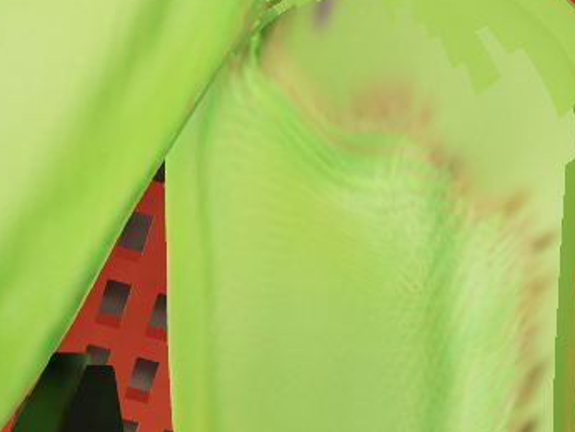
- Would you say the spot at (477, 352) sits under 26 cm away from the camera? Reply YES or NO.
- YES
- Camera distance of the spot at (340, 12)? (in cm)
- About 12.3 cm
- The spot at (255, 74) is how far from the camera? (in cm)
- About 12.1 cm
- What depth would a depth sensor at the camera report for the spot at (272, 389)? (in cm)
- About 12.8 cm
- Work out how far the spot at (52, 389) is from the camera's viewpoint. (in cm)
- About 13.3 cm
